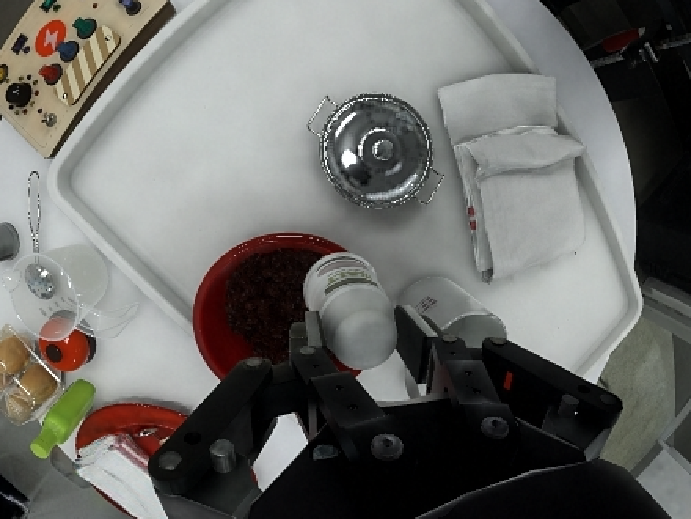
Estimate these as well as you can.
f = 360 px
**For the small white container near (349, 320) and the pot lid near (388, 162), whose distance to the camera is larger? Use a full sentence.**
Of the small white container near (349, 320) and the pot lid near (388, 162), the more remote from the camera is the pot lid.

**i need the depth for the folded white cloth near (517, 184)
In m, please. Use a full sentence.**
The depth of the folded white cloth near (517, 184) is 0.338 meters.

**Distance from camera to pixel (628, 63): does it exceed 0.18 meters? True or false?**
true

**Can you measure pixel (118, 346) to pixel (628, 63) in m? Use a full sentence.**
Pixel (118, 346) and pixel (628, 63) are 0.663 meters apart.

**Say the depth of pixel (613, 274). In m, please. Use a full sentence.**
Pixel (613, 274) sits 0.417 meters from the camera.

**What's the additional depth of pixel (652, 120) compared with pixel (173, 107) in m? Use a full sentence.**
From the viewpoint, pixel (652, 120) is farther than pixel (173, 107) by approximately 0.915 meters.

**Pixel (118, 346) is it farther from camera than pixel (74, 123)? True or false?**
true

